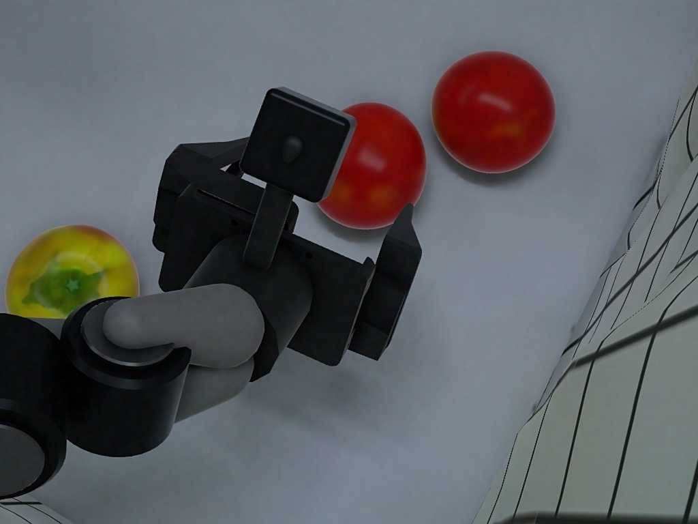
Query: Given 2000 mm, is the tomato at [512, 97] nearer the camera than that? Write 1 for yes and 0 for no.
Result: 1
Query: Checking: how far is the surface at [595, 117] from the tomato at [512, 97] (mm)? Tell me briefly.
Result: About 82 mm, straight-line.
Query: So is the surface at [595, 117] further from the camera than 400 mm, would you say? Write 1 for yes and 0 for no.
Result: 1
